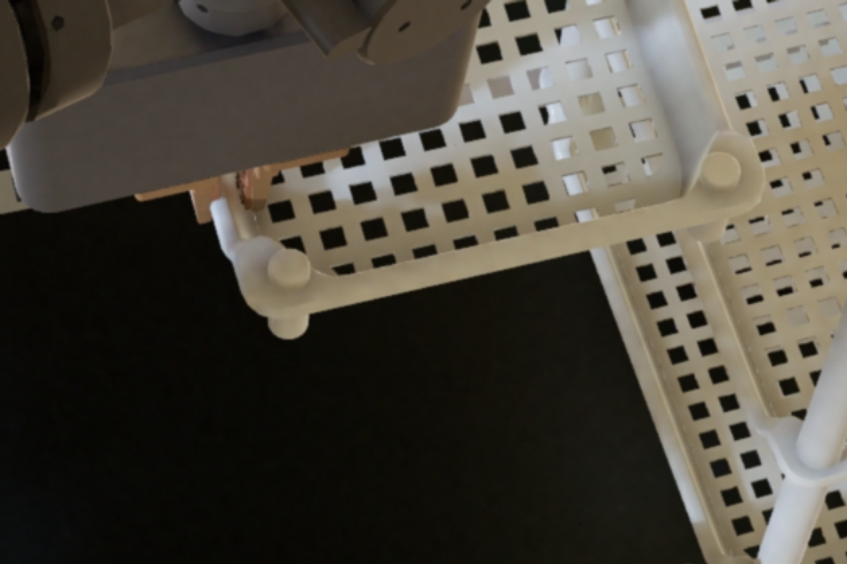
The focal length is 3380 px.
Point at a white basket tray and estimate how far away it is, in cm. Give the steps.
Pixel: (719, 162)
Edges: (211, 211), (719, 94)
Span in pixels = √((719 − 211)² + (211 − 94)²) = 521 px
Actual span ≈ 17.4 cm
Distance from the camera = focal length × actual span / span in pixels = 3380 × 17.4 / 521 = 112.9 cm
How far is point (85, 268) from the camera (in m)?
1.52
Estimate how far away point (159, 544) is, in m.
1.47
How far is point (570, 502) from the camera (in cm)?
148.9
